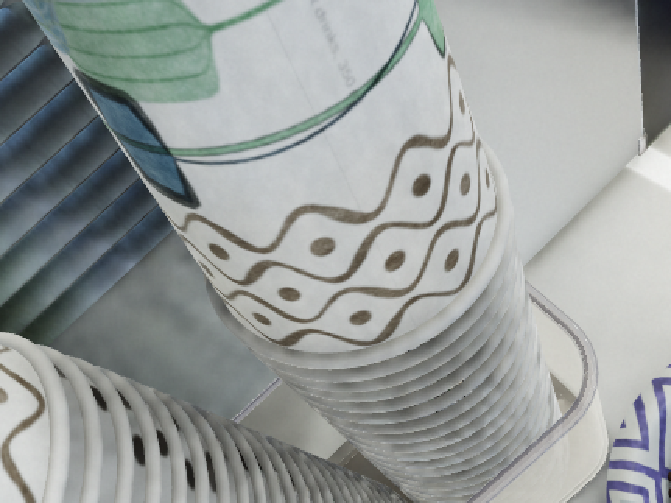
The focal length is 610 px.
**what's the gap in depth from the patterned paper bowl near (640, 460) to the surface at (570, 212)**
about 10.6 cm

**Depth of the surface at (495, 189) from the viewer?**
about 16.0 cm

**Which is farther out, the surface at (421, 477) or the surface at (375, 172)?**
the surface at (421, 477)

